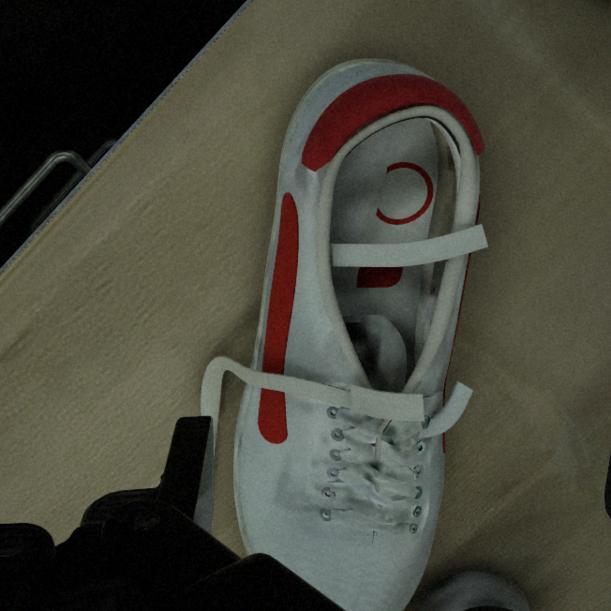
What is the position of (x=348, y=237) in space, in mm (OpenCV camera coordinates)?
(16, -26, 276)

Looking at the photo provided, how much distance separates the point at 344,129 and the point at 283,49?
7.9 centimetres

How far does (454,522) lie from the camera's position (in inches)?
13.21

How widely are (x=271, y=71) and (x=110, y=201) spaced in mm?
81

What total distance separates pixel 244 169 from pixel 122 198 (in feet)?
0.164

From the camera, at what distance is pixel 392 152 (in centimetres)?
26.9

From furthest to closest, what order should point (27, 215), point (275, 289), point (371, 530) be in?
point (27, 215)
point (371, 530)
point (275, 289)

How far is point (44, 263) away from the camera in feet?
0.959

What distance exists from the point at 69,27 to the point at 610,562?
101.9cm

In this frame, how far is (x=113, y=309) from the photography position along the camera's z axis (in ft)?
0.981

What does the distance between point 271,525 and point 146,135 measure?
164 millimetres

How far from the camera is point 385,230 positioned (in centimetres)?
27.7

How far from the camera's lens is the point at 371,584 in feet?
0.972

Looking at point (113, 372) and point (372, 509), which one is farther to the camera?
point (113, 372)

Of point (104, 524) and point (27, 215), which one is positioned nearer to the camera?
point (104, 524)

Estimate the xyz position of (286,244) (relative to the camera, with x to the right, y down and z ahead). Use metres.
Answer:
(-0.007, -0.021, 0.251)

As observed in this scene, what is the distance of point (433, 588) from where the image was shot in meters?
0.339

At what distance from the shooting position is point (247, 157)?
28.5 cm

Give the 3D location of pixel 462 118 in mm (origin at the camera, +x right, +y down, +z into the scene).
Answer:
(45, -54, 212)

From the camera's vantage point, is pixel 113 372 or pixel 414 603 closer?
pixel 113 372

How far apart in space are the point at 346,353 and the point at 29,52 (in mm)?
1009

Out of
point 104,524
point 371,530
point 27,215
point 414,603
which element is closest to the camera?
point 104,524

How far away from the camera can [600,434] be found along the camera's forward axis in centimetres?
32.6
